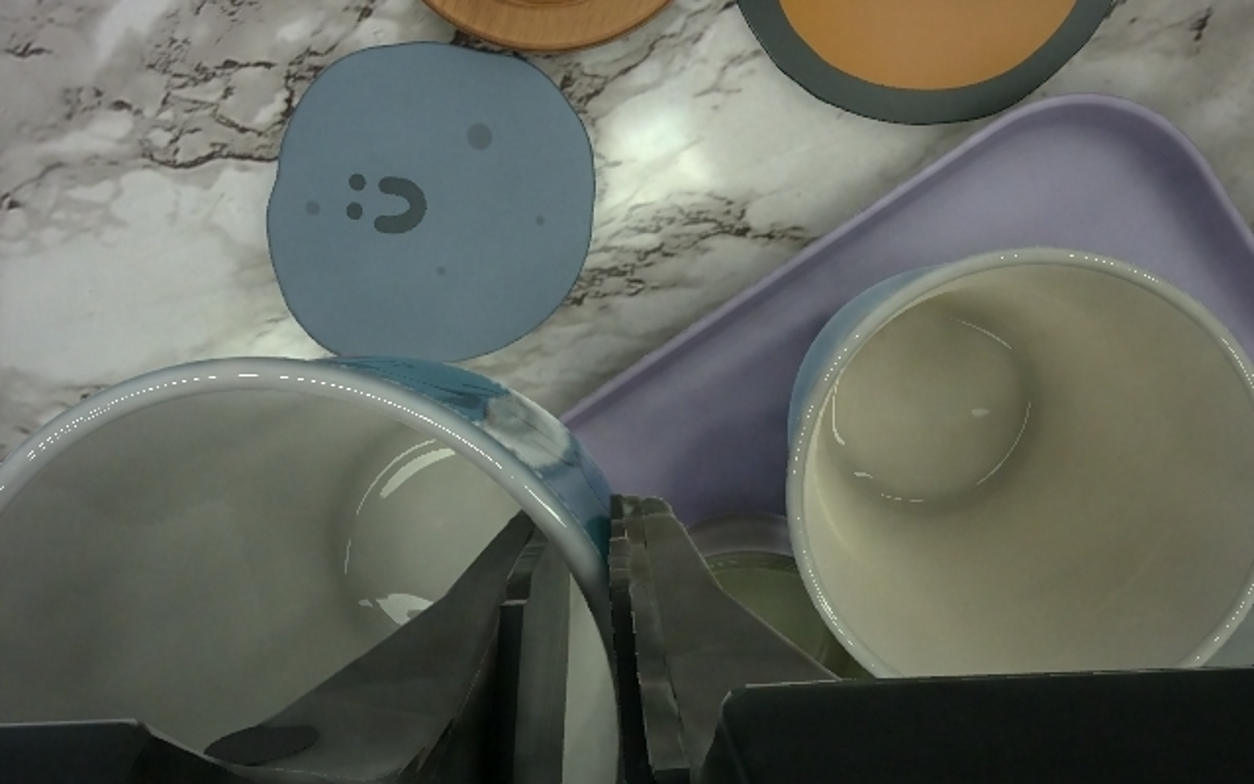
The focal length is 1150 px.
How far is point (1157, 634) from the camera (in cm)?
20.6
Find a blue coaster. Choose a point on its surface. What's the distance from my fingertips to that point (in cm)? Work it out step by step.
Where the fingertips would meet: at (599, 496), depth ~ 14.3 cm
Blue coaster: at (469, 261), depth ~ 30.1 cm
Ahead = object depth - fingertip depth = 30.1 - 14.3 = 15.8 cm
Right of the fingertips ~ -3.8 cm
Down from the fingertips ~ -4.7 cm
Straight-line distance = sqrt(ahead**2 + right**2 + down**2) = sqrt(15.8**2 + (-3.8)**2 + (-4.7)**2) = 16.9 cm
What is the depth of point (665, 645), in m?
0.094
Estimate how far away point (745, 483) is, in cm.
30.4
